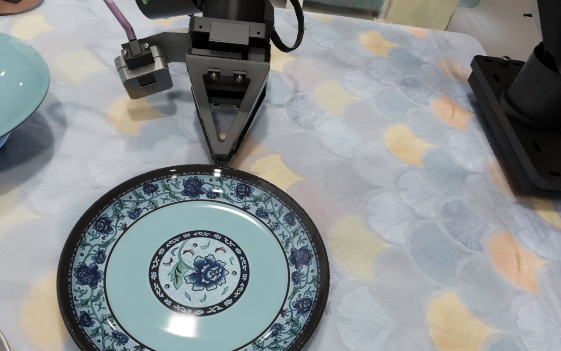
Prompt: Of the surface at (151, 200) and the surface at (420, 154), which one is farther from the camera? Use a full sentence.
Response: Of the surface at (420, 154) and the surface at (151, 200), the camera is farther from the surface at (420, 154).

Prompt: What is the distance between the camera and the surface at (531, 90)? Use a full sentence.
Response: The range from the camera to the surface at (531, 90) is 16.7 inches.

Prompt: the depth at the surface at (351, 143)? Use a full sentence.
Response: The distance from the camera to the surface at (351, 143) is 17.8 inches.

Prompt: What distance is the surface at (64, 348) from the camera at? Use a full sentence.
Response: Along the camera's viewing axis, the surface at (64, 348) is 10.9 inches out.

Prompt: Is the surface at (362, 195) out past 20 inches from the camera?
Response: no

